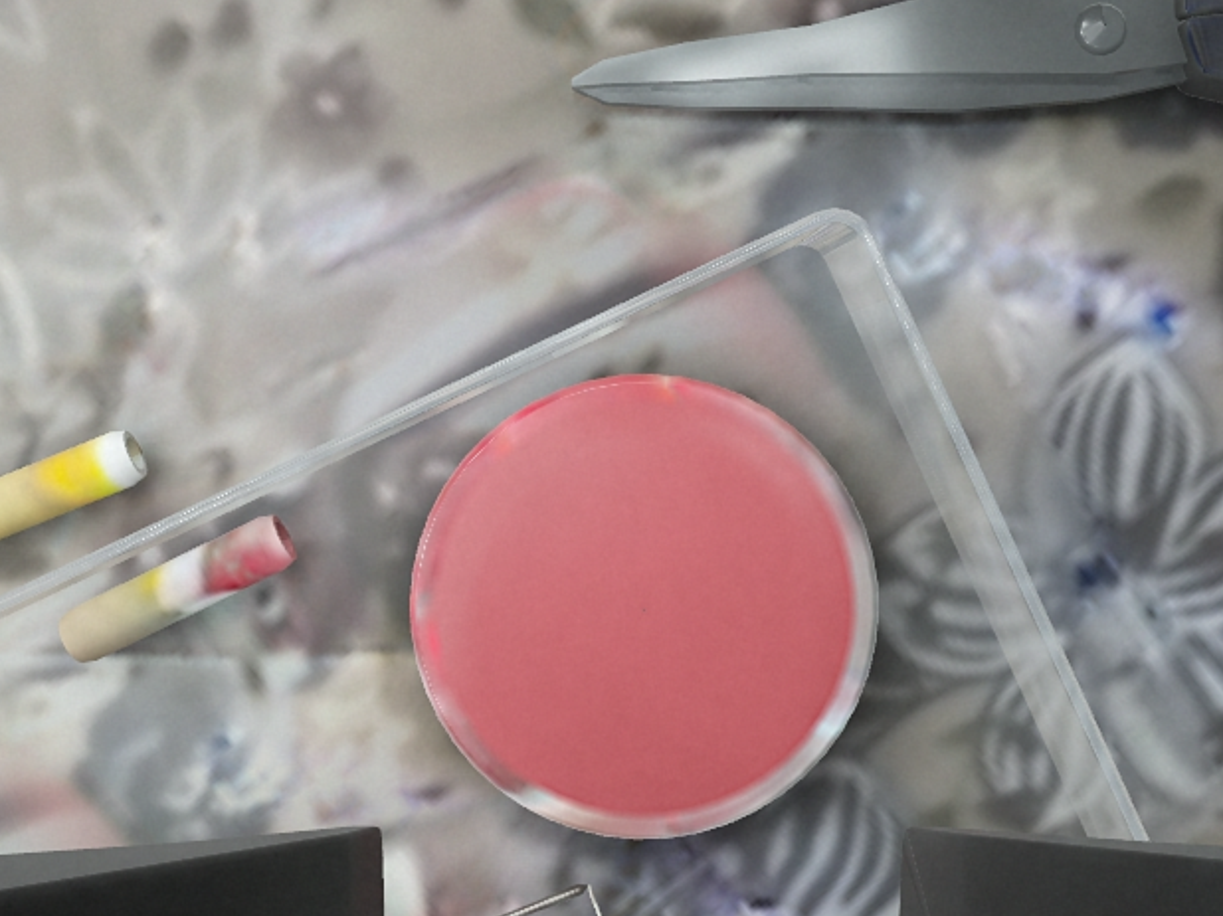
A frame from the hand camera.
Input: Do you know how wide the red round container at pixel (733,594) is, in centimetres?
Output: 4.7 centimeters
